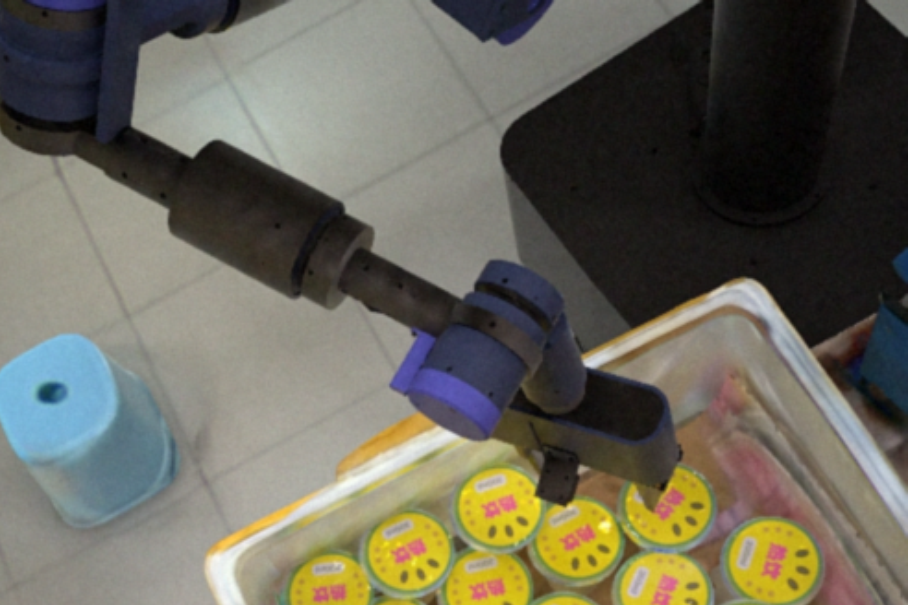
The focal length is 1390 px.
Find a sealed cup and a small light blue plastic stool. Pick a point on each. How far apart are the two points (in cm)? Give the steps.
Sealed cup: pixel (781, 556), depth ≈ 129.6 cm
Small light blue plastic stool: pixel (48, 401), depth ≈ 226.9 cm
Offset across the image ≈ 88.9 cm
Depth offset = 226.9 − 129.6 = 97.3 cm
Total distance = √(offset across the image² + depth offset²) = √(88.9² + 97.3²) = 131.8 cm
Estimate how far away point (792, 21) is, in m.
1.548
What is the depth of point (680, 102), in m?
2.034
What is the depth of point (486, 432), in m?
0.857
